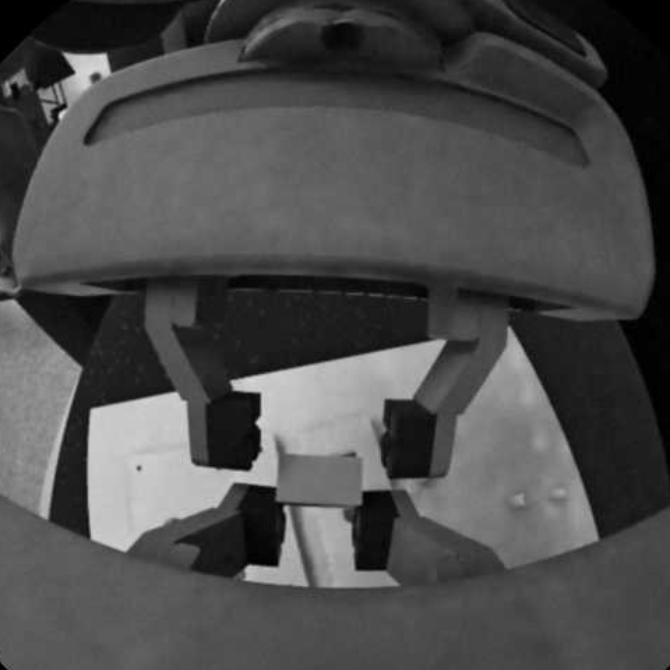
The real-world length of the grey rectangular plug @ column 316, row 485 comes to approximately 0.021 metres.
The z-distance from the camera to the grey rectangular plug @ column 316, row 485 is 0.072 metres.
